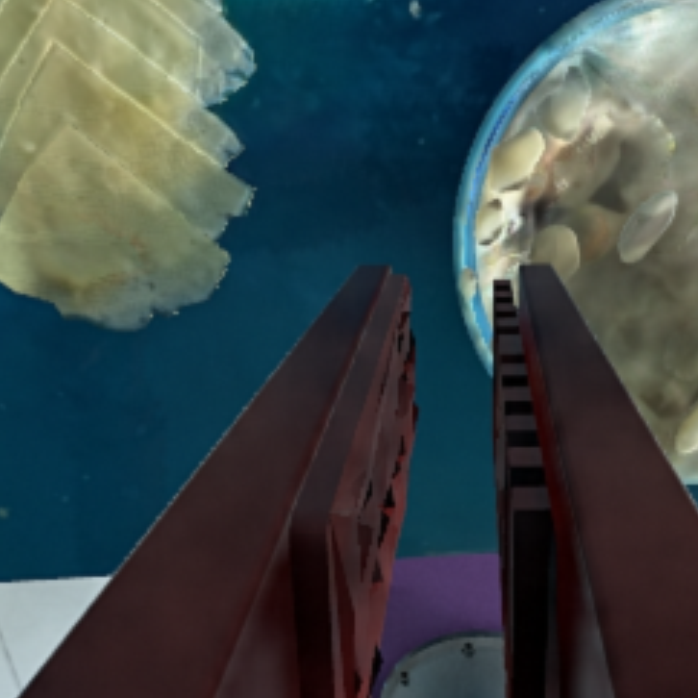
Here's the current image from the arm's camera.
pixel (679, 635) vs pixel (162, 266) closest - pixel (679, 635)
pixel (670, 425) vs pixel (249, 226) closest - pixel (670, 425)
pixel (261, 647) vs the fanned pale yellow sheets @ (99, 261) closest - pixel (261, 647)
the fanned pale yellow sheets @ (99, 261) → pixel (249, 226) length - 4.9cm
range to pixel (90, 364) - 24.4cm
